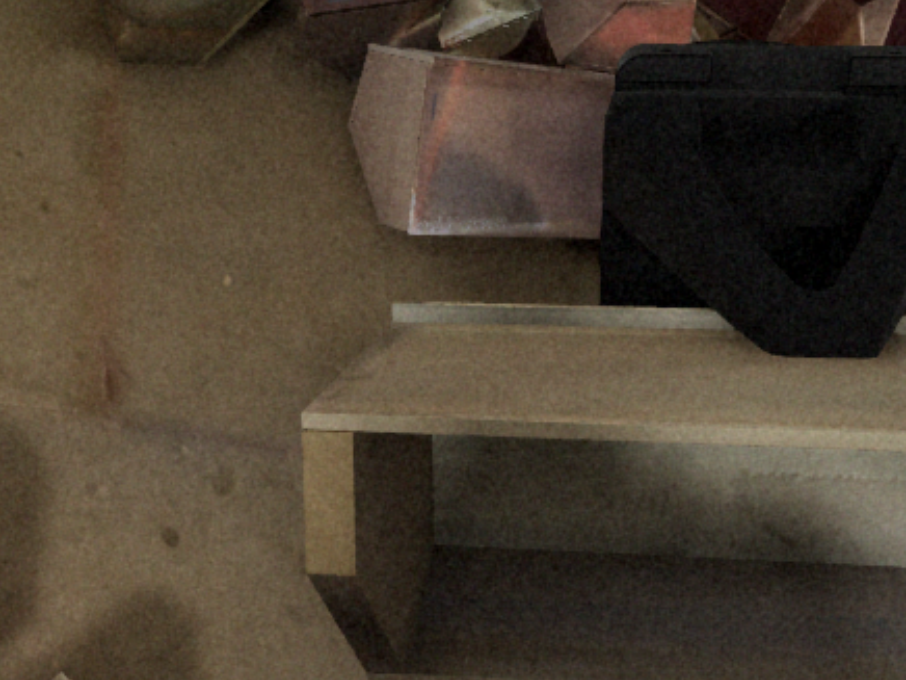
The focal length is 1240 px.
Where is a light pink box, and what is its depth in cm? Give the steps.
Position in the image: (483, 169)
Opposite edges: (468, 234), (485, 58)
Size in pixels = √((485 - 468)² + (234 - 58)²) = 177 px
Physical size ≈ 6.3 cm
Distance = focal length · physical size / size in pixels = 1240 · 6.3 / 177 = 44.1 cm
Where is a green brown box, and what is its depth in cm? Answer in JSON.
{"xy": [158, 13], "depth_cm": 40.5}
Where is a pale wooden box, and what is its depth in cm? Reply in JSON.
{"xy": [861, 481], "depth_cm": 20.3}
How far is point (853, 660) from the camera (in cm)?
19.0
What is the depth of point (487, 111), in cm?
44.9
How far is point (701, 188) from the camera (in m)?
0.211
